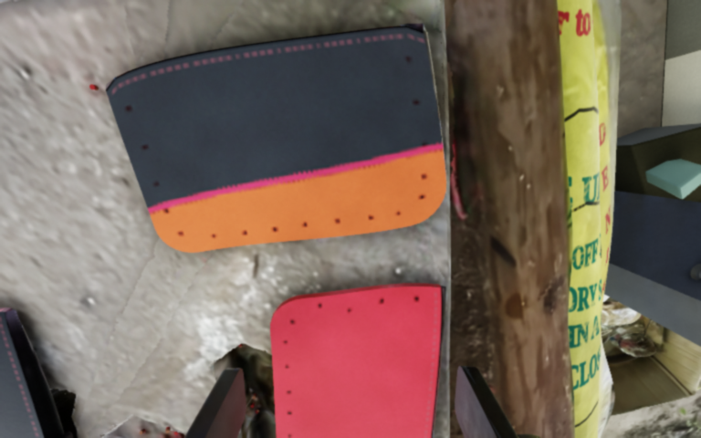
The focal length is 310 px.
### How far back from the flat leather panel located at (263, 109) is the spot at pixel (643, 66) along the optical axis (inches)?
about 30.1 in

### Distance of the spot at pixel (345, 418) from the lens (inches)?
about 5.4 in

### What is the Euclidean distance between the flat leather panel located at (263, 109) and the spot at pixel (643, 66) (inches)?
about 47.7 in

### Does the spot at pixel (207, 85) fall at a range of less than 8 in from the camera?
yes

### How far is the spot at pixel (207, 85) to the spot at pixel (155, 210) (inches)?
about 1.9 in

### Is the spot at pixel (351, 46) at a shallower depth than the spot at pixel (68, 252)?
yes

